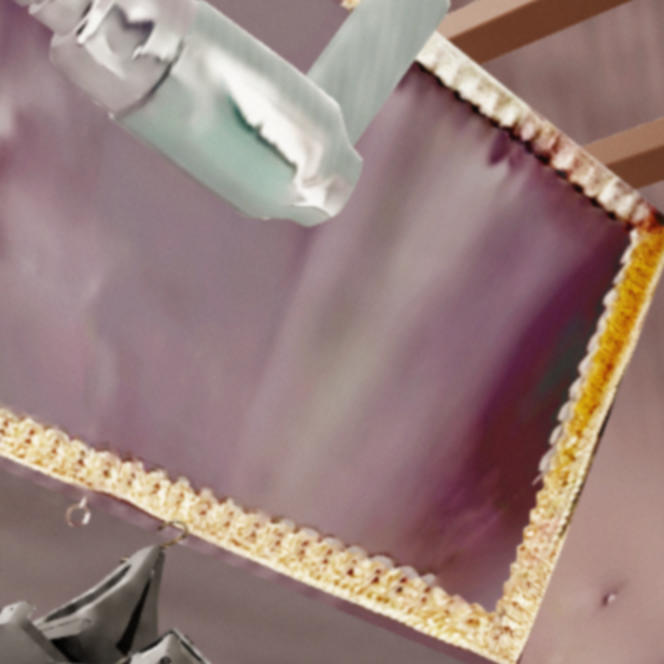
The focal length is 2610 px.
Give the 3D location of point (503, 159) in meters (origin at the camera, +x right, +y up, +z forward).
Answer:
(0.096, 0.097, 1.463)

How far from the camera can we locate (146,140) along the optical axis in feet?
4.328

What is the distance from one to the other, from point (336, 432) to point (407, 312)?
0.269 ft

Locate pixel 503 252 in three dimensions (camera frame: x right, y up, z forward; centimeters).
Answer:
(9.5, 4.4, 145.3)

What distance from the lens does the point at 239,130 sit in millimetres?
1299

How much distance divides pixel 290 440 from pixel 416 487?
0.081 m

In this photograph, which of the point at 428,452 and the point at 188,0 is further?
the point at 428,452

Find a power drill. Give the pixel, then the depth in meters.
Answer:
(144,20), 1.279 meters

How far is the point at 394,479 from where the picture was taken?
54.81 inches

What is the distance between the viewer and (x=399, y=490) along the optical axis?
139.3 cm

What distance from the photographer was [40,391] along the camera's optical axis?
4.236 ft

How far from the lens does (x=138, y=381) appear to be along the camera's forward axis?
1321 millimetres

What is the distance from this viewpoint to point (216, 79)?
1.294m

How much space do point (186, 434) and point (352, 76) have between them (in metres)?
0.207

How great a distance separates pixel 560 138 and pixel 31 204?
33.6 cm

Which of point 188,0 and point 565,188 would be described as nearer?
point 188,0

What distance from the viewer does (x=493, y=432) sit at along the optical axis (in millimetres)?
1431

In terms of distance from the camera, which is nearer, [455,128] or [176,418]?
[176,418]
